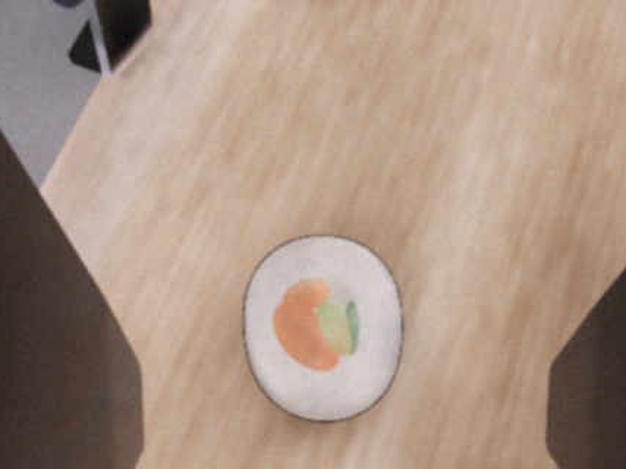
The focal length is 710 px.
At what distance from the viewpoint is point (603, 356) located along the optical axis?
0.245ft

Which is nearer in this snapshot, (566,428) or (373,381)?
(566,428)

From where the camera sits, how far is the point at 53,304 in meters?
0.062

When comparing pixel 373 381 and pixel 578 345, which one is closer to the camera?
pixel 578 345

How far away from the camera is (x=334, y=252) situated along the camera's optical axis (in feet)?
0.468

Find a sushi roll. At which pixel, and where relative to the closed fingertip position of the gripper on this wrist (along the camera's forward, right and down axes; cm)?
(334, 349), offset (4.6, 0.0, 0.1)

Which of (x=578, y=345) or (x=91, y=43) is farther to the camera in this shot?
(x=91, y=43)

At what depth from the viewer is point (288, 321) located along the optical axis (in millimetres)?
139

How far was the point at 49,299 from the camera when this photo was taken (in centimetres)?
6.1

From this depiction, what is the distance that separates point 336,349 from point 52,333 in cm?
8.2

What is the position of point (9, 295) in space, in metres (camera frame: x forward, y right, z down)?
(0.054, -0.023, 0.005)

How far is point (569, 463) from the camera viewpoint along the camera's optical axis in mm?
84

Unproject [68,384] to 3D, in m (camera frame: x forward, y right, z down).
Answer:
(0.065, -0.023, 0.014)

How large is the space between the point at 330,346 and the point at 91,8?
0.104m

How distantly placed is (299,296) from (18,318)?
0.087 meters

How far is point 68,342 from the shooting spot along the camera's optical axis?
2.57 inches

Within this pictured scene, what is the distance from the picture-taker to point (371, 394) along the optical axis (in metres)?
0.139
